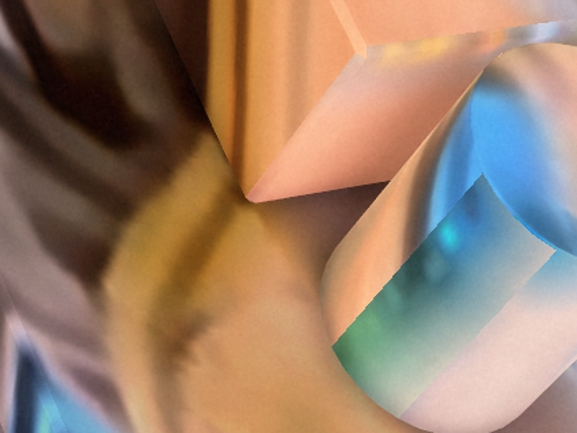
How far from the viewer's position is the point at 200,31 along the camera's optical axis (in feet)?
2.30

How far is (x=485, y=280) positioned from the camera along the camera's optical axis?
63.6cm

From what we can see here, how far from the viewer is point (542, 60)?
0.65 metres

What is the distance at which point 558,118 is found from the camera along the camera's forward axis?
641 millimetres

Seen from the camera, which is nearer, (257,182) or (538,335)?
(538,335)

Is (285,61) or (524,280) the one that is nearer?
(524,280)

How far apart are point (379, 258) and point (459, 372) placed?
1.32 inches

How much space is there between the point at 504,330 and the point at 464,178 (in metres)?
0.04

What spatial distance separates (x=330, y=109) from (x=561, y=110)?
5.8 cm

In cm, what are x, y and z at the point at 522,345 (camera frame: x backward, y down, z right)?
(-64.9, 3.1, 5.5)

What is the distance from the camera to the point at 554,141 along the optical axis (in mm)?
637

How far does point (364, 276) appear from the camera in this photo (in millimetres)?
669

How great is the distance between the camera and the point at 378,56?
0.65m

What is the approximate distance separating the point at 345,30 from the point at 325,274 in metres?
0.07

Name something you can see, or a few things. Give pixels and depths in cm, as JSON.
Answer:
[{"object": "short cylinder", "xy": [462, 291], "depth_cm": 64.2}]

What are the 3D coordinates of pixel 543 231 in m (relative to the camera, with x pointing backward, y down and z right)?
(-0.620, 0.003, 0.058)

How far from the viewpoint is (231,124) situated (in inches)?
27.39
